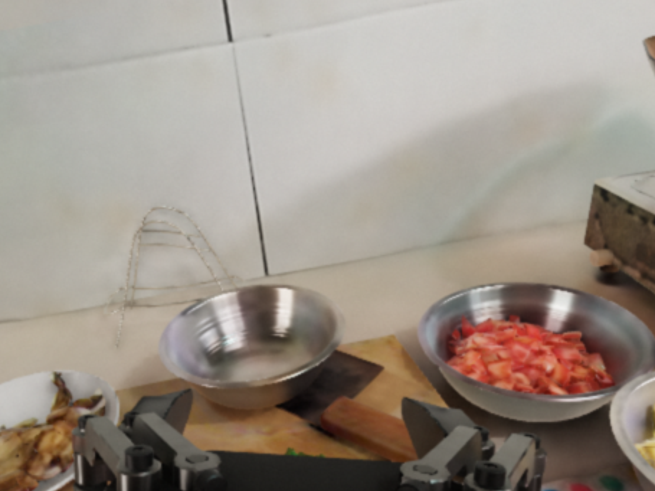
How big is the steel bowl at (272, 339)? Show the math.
Real size ~ 15.7 cm
Opposite edges: (158, 346), (338, 346)
Size in pixels = 338 - 158 = 180 px
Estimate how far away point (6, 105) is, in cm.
63.5
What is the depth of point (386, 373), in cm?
49.9
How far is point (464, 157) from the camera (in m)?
0.717
